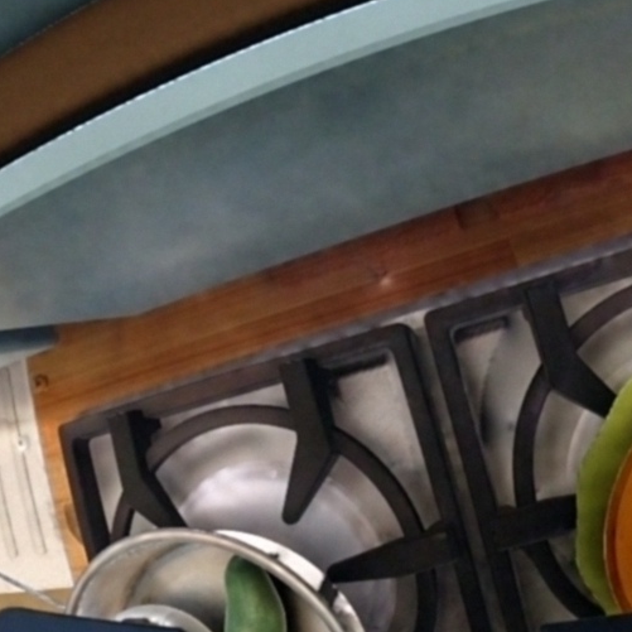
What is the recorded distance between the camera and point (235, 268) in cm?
15.3

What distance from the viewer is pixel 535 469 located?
17.8 centimetres

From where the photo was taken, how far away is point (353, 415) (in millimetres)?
196

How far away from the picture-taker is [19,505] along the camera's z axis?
0.245 metres

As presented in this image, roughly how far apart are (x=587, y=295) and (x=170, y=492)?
155 mm

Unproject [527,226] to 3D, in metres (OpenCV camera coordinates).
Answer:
(0.071, -0.030, 0.200)

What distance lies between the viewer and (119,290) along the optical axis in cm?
13.0

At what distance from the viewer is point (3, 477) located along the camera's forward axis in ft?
0.817

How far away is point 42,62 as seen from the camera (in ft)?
0.294

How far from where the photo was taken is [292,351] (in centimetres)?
20.5

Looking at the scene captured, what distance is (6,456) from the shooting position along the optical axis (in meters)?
0.249

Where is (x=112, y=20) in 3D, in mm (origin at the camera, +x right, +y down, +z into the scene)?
(-32, -46, 86)

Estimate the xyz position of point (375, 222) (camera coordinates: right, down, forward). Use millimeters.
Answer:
(14, -23, 150)
